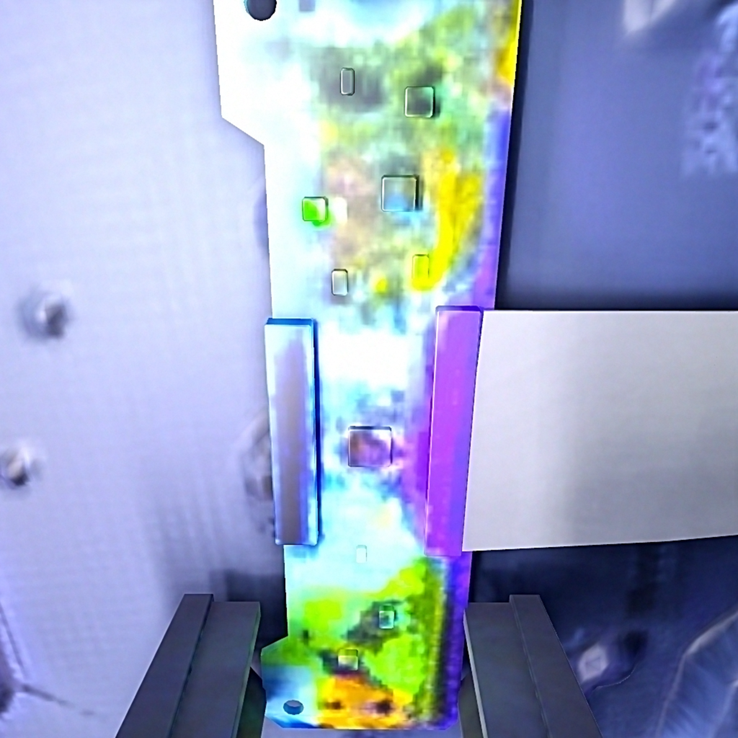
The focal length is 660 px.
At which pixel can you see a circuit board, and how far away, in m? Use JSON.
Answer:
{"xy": [389, 285], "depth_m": 0.083}

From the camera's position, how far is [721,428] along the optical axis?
0.312ft

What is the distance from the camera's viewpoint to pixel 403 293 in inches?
3.27

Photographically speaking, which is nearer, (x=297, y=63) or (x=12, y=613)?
(x=297, y=63)

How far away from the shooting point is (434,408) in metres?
0.087

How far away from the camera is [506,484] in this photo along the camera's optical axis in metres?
0.094

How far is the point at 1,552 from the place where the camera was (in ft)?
0.360

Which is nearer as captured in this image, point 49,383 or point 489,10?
point 489,10

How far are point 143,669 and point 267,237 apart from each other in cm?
8.4

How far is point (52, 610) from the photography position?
0.115m

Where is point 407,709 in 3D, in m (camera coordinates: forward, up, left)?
(0.112, -0.058, -0.007)

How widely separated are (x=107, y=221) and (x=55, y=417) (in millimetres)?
32

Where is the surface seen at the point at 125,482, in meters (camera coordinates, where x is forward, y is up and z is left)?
(0.105, -0.018, 0.039)

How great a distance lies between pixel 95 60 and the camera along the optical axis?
0.081 meters

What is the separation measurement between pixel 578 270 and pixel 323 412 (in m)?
0.042

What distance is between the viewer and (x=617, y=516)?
99mm

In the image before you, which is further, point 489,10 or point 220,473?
point 220,473

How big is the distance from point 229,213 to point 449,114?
3.2cm
